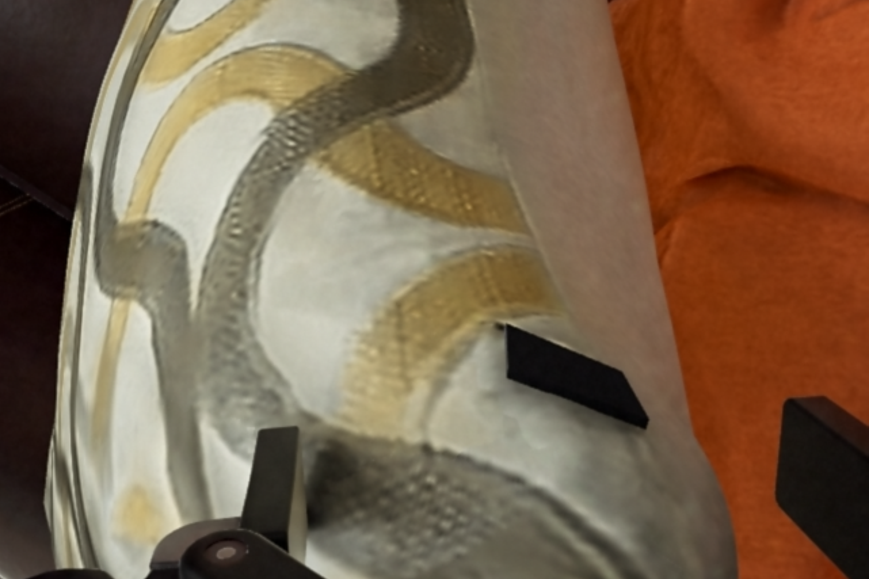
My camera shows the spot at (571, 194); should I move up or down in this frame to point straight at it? up
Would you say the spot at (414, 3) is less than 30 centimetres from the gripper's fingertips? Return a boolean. true
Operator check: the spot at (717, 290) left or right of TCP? right
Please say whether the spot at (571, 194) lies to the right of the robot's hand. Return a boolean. true
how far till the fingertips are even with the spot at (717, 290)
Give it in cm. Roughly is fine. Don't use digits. thirteen centimetres
